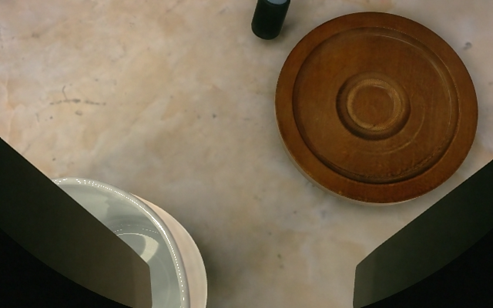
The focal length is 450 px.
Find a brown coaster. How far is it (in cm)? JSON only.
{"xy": [376, 70], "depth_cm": 25.3}
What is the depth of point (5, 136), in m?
0.26
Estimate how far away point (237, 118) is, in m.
0.26
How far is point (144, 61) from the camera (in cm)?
26.6
